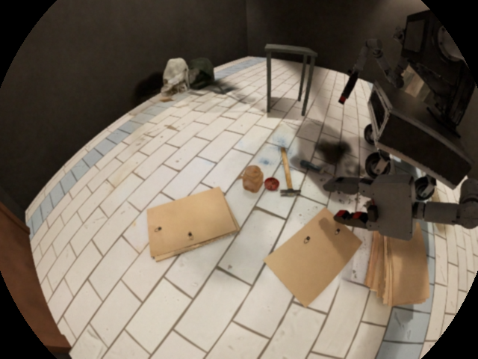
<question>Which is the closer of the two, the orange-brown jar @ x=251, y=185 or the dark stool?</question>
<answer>The orange-brown jar.</answer>
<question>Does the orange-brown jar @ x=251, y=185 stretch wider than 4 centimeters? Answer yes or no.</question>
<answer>Yes.</answer>
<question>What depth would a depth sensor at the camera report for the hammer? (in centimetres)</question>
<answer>Approximately 72.3 centimeters.</answer>
